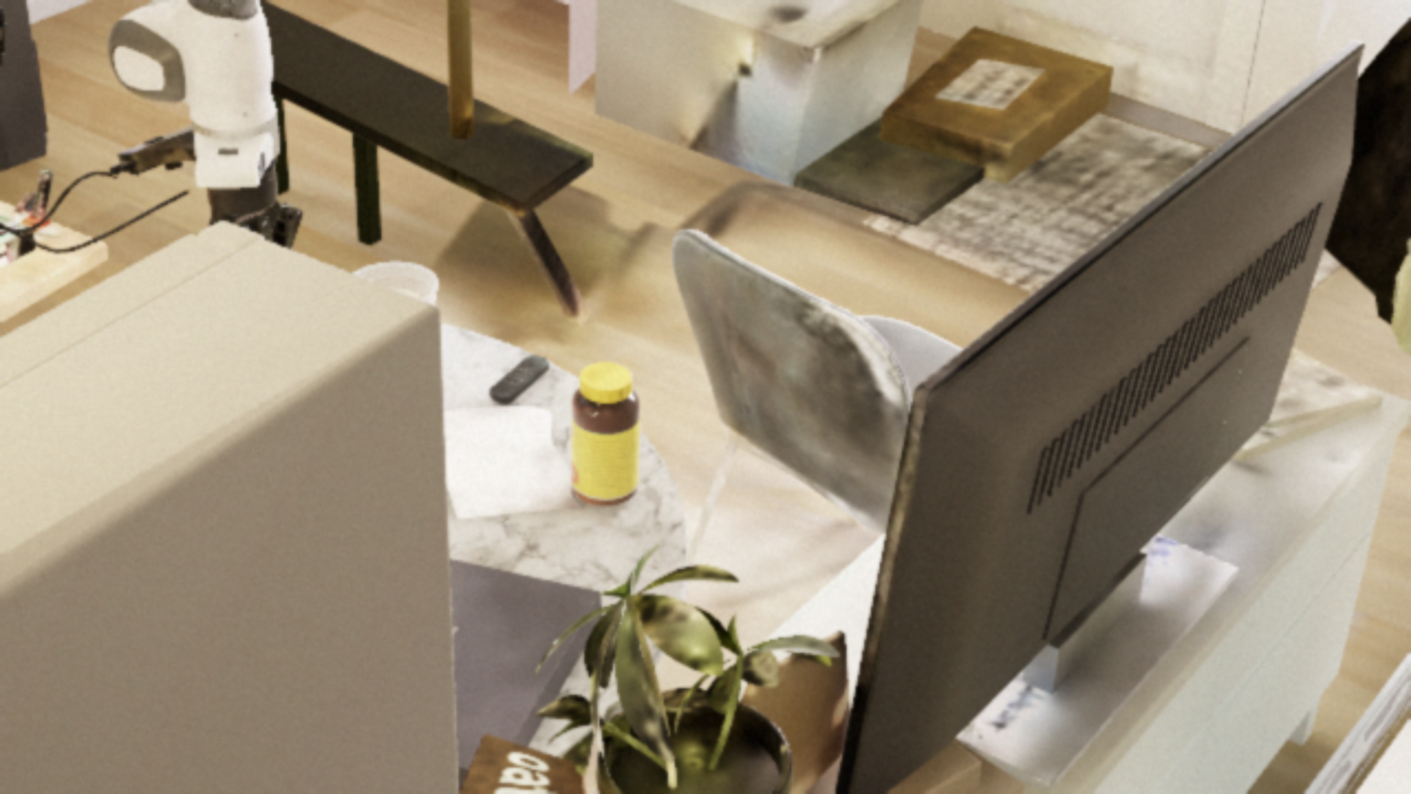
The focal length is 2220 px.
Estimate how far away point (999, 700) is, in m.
2.538
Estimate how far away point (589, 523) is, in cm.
258.1
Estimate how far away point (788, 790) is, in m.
2.036
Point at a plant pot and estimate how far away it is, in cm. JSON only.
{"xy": [695, 762], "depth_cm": 208.5}
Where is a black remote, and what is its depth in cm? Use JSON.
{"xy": [512, 380], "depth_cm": 280.4}
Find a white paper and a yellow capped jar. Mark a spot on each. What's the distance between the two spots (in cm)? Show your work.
White paper: at (494, 446), depth ≈ 270.3 cm
Yellow capped jar: at (616, 455), depth ≈ 256.6 cm
Difference across the image ≈ 15.3 cm
Depth difference = 270.3 - 256.6 = 13.7 cm
Distance = √(difference across the image² + depth difference²) = √(15.3² + 13.7²) = 20.5 cm
